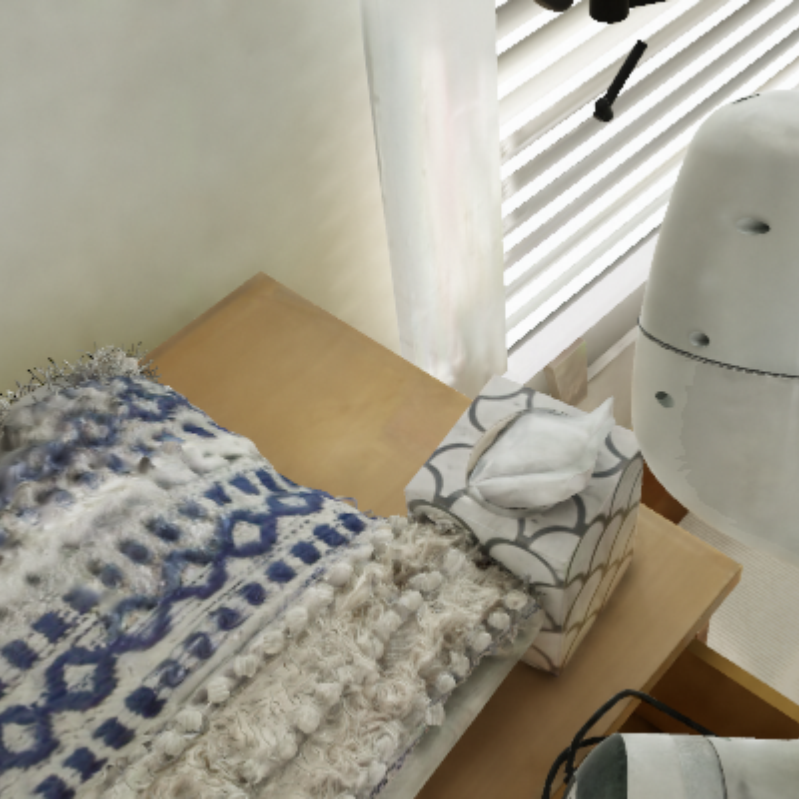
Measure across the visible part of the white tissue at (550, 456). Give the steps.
Actual size ≈ 8.0 cm
Endpoints: (473, 472), (600, 446)
Size in the image = √((600 − 473)² + (472 − 446)²) = 130 px
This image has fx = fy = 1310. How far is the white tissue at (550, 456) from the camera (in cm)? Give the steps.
Distance from the camera = focal length × actual size / size in the image = 1310 × 8.0 / 130 = 80.6 cm
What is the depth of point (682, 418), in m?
0.56
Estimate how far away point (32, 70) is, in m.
0.90
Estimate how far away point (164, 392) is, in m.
0.92
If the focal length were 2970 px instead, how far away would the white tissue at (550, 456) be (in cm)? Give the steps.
Distance from the camera = focal length × actual size / size in the image = 2970 × 8.0 / 130 = 182.8 cm
